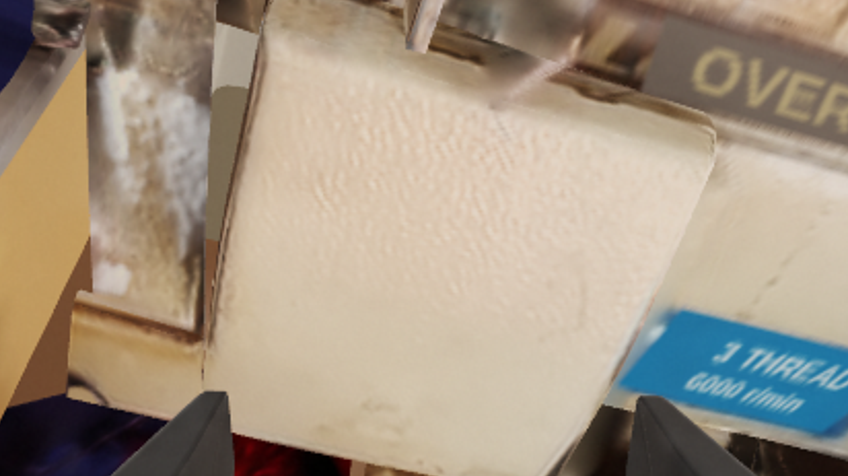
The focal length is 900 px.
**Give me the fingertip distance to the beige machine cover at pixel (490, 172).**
Approximately 2.1 inches.

